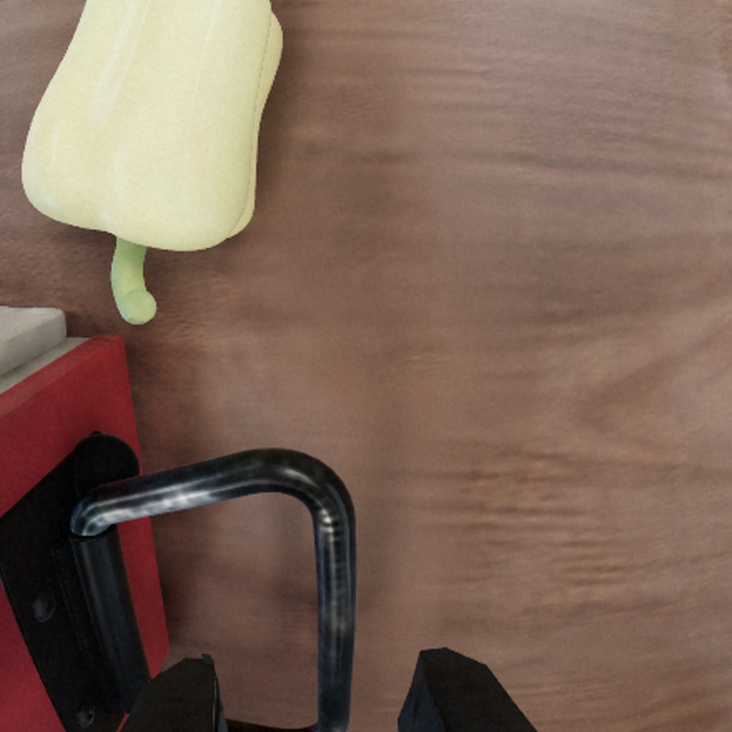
camera depth of the yellow bell pepper near (140, 82) (inches): 3
distance from camera to the point at (365, 381) (inches): 5
larger camera distance the point at (696, 438) or the point at (37, 100): point at (696, 438)
greater camera distance (the point at (691, 709), the point at (200, 513)): point at (691, 709)
the point at (385, 85) camera distance (inches): 4
the point at (623, 623) distance to camera (inches): 6
Euclidean the yellow bell pepper near (140, 82)–the point at (696, 438) (inches): 6
